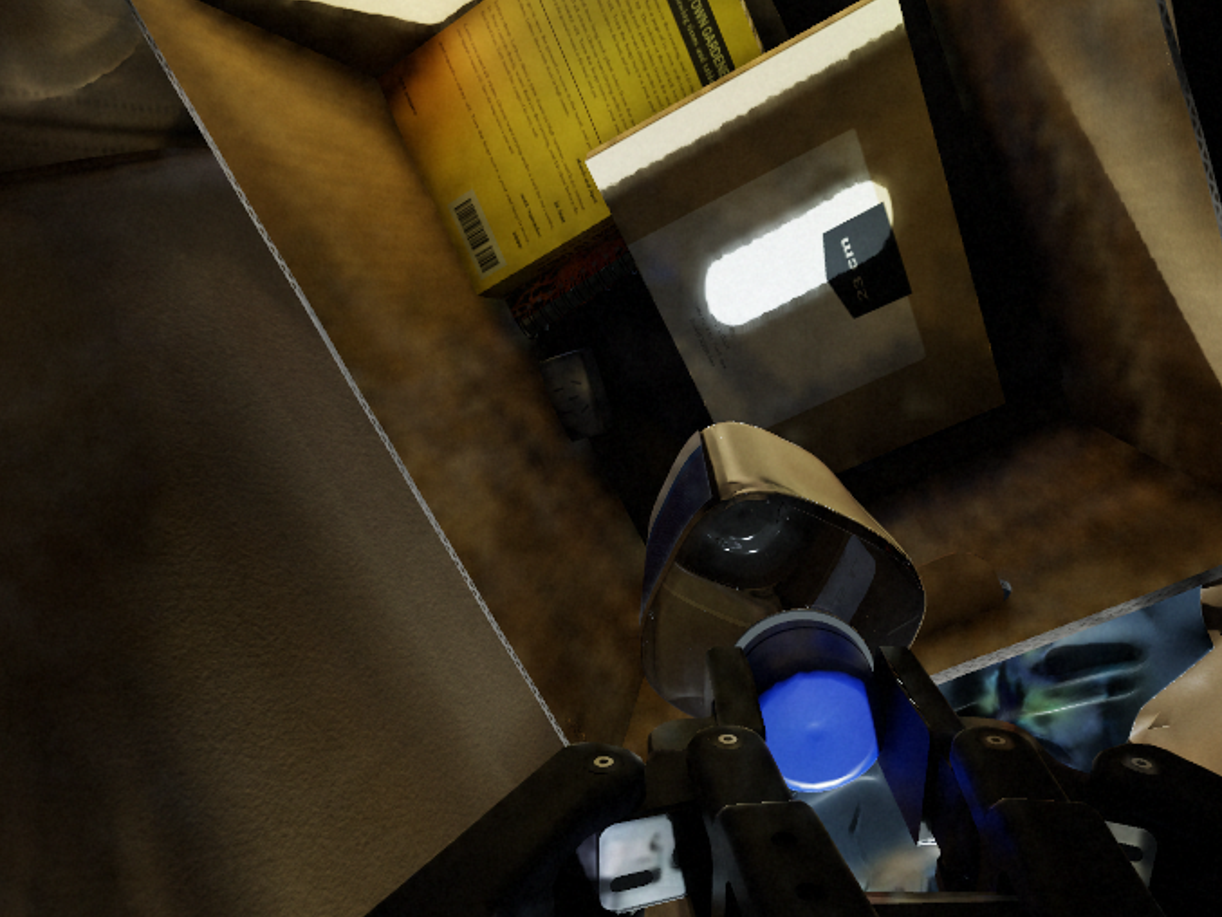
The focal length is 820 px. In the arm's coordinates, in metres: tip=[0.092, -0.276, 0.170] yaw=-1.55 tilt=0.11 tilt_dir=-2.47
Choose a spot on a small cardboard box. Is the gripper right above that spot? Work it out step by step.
Small cardboard box: at (854, 269)
Where the gripper would land: (720, 503)
Error right in the picture ~ 0.097 m
Error up in the picture ~ 0.068 m
Picture right, in the arm's axes = (cos(yaw), sin(yaw)) = (cos(-1.55), sin(-1.55)) = (0.021, -1.000)
Picture up, in the arm's axes = (-sin(yaw), cos(yaw)) = (1.000, 0.021)
Move = error right * picture right + error up * picture up = 0.097 * (0.021, -1.000) + 0.068 * (1.000, 0.021) = (0.070, -0.096) m
New position = tip + move = (0.092, -0.276) + (0.070, -0.096) = (0.162, -0.372) m
Length of the move = sqrt(0.070**2 + (-0.096)**2) = 0.119 m
Lined up (within 0.02 m)? 0.119 >= 0.02, so no
